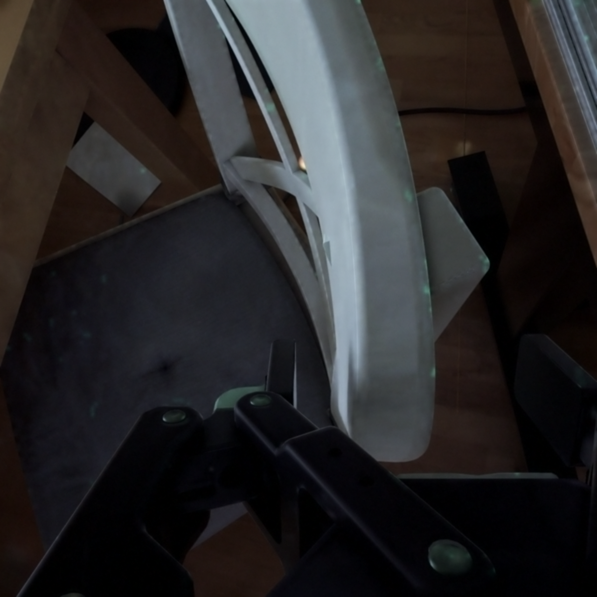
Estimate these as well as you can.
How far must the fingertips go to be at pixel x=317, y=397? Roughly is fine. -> I'd put it at 41 cm.
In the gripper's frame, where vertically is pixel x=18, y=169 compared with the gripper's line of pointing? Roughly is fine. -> Move 3 cm up.
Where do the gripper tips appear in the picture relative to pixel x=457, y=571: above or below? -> In the picture, the gripper tips are above pixel x=457, y=571.
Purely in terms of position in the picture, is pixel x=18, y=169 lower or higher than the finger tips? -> Pixel x=18, y=169 is higher in the picture.
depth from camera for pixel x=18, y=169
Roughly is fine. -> Close to 48 cm.
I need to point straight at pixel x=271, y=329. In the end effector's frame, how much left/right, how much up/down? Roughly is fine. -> To line the gripper up with pixel x=271, y=329 in its own frame, it should move 7 cm to the left and 15 cm down.
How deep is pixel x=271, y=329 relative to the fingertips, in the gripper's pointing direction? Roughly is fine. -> 40 cm forward.
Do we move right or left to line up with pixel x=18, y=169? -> Should be left.
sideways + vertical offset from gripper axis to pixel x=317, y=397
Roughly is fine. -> You'd move 1 cm to the left and 21 cm down.
